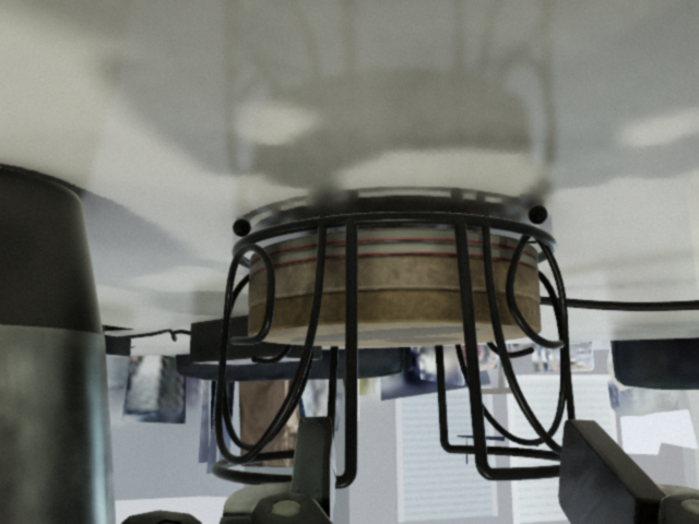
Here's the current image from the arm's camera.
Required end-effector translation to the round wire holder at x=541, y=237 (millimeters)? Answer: Right: 40mm, up: 42mm, forward: 60mm
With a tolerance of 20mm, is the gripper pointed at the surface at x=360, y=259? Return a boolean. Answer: False
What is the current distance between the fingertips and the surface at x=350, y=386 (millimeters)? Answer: 36mm
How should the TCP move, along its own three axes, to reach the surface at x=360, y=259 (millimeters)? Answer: Left: 17mm, up: 38mm, forward: 46mm
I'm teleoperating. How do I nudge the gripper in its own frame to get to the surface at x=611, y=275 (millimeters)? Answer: Right: 121mm, up: 1mm, forward: 196mm
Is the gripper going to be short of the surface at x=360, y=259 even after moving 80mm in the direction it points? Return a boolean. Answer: False
